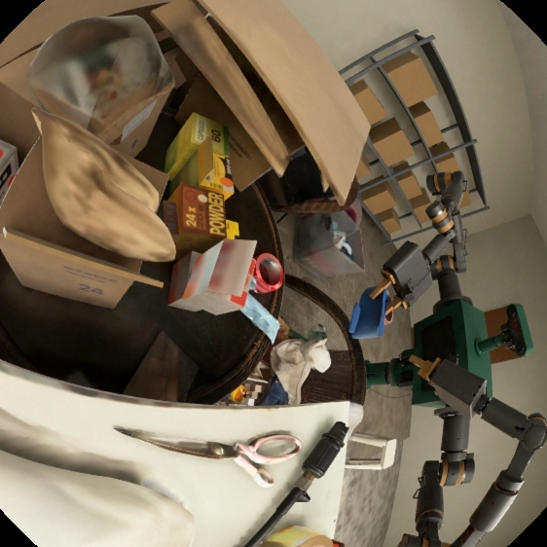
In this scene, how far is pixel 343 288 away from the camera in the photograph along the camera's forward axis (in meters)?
2.435

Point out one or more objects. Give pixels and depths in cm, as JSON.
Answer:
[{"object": "brown packing paper", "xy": [93, 190], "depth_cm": 17.2}, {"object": "pink-handled scissors", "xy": [194, 450], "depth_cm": 19.4}]

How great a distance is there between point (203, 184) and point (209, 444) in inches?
16.30

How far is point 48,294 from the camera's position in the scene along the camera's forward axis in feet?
0.975

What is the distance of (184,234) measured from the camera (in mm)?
376

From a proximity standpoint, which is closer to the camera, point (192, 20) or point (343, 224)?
point (192, 20)

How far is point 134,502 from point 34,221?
0.893ft

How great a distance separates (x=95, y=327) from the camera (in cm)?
35.0

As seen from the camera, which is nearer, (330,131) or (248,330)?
(330,131)

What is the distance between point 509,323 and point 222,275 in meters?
0.766

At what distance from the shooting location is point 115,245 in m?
0.191

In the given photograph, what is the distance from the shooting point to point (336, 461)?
332mm

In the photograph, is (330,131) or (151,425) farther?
(330,131)

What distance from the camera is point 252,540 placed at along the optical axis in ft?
0.583

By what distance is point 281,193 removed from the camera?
147.7cm

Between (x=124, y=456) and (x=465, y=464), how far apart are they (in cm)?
83.9

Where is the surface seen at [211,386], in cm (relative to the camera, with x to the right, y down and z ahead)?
(-13.0, 23.8, 47.1)

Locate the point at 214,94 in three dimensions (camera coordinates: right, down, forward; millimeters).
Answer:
(-142, -432, 477)
